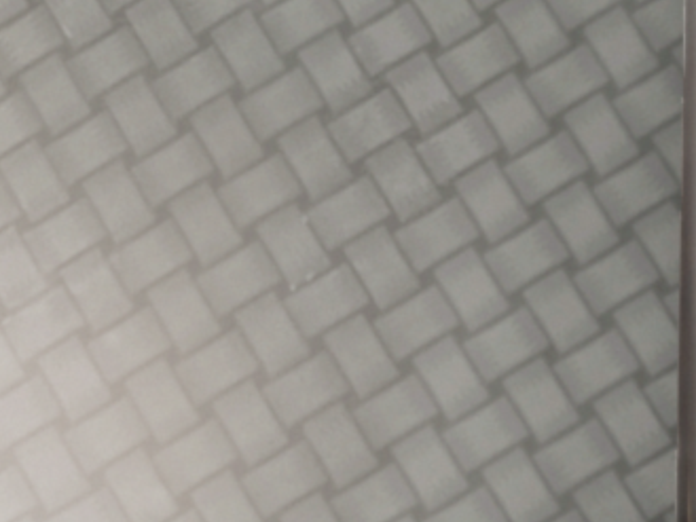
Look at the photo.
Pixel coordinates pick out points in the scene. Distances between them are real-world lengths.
The distance separating point [532, 508] and point [309, 136] is roughly seven centimetres.
Along the camera's viewing axis, point [199, 453] is eighteen centimetres out.
Judging by eye, point [538, 510] is seventeen centimetres from the camera.
Looking through the camera, point [309, 136] is about eighteen centimetres away.
From where the picture was taken, point [286, 235] is about eighteen centimetres away.
In this image, the depth of point [532, 508] is roughly seventeen centimetres.
